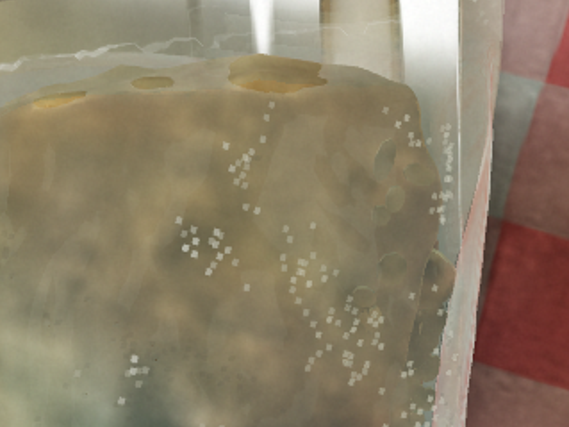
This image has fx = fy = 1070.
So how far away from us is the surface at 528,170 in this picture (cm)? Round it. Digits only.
22
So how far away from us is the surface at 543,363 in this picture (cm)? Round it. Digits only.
23
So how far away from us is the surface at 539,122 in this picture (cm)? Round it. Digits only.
22
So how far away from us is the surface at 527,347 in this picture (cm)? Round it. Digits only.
23
